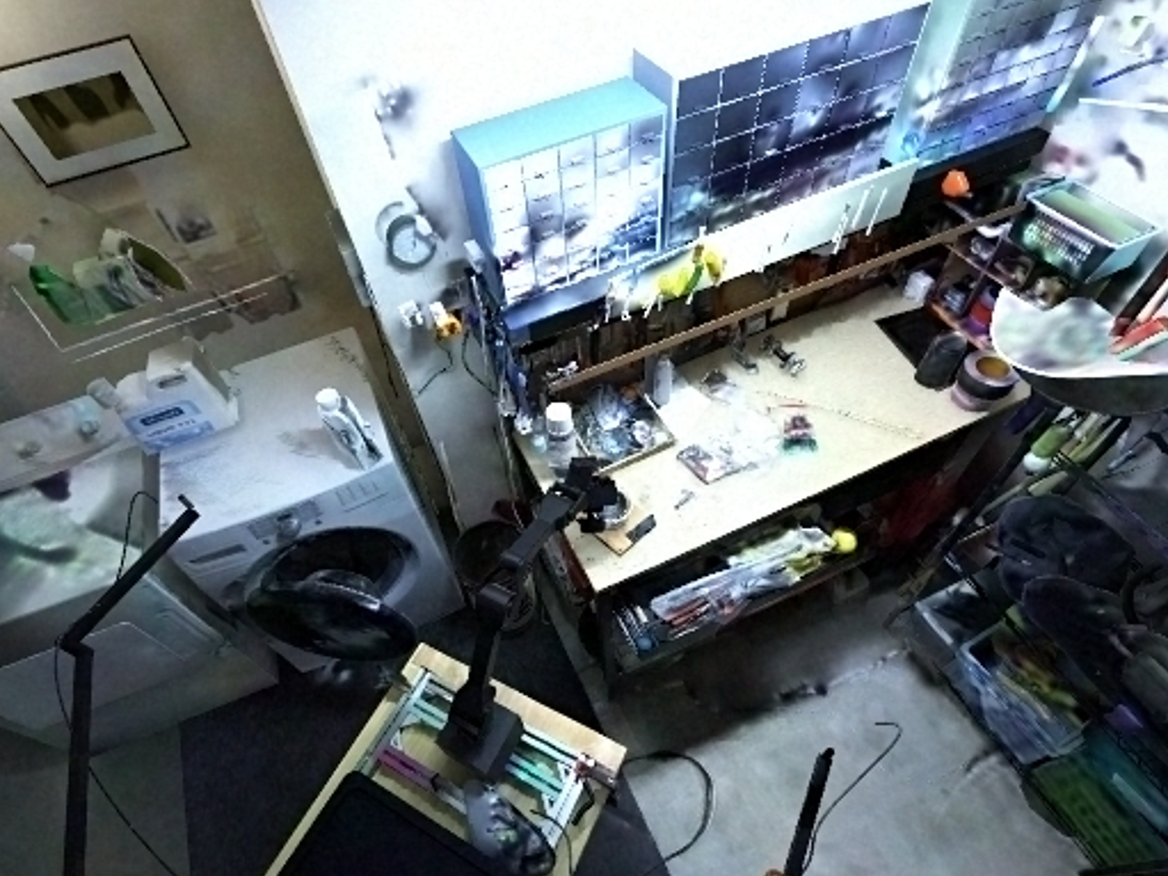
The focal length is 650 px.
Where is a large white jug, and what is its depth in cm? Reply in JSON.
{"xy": [179, 387], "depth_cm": 185.3}
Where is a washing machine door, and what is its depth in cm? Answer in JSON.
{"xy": [334, 614], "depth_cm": 188.7}
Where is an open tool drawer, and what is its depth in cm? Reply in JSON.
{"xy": [670, 579], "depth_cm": 185.9}
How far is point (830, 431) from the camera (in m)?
1.845
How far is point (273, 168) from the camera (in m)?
2.014
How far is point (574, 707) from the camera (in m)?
2.357
